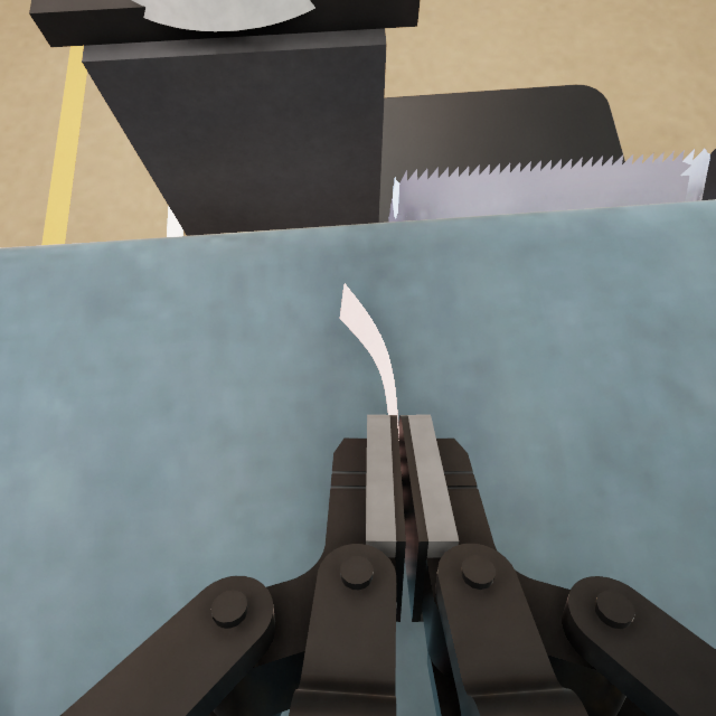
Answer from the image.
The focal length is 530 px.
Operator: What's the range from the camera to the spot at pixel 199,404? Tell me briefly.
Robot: 7.4 in or so.
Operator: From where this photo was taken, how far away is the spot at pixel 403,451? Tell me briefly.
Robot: 4.4 in or so.
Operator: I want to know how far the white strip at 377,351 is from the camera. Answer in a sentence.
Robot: I'd estimate 5.4 in.
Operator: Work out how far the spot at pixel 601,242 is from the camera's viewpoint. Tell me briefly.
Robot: Roughly 8.1 in from the viewpoint.
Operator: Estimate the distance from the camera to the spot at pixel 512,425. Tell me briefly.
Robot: Maybe 7.3 in.
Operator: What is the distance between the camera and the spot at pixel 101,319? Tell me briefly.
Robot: Maybe 7.8 in.
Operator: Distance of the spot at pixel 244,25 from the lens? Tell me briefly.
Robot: 9.0 in.
